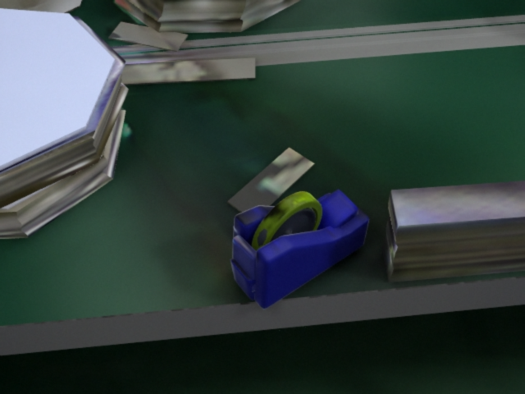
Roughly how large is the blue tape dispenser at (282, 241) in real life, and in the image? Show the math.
True span: about 17.6 cm
Edge pixels: (233, 274), (348, 198)
Apparent span = sqrt((348 - 233)^2 + (274 - 198)^2) = 138 px
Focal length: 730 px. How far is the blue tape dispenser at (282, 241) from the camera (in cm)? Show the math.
Distance from the camera = focal length * true span / apparent span = 730 * 17.6 / 138 = 93.1 cm
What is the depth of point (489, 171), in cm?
107.4
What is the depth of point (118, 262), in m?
0.971
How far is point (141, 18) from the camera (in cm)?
132.4
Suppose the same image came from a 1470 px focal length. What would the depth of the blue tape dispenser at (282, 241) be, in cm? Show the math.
Distance from the camera = focal length * true span / apparent span = 1470 * 17.6 / 138 = 187.5 cm
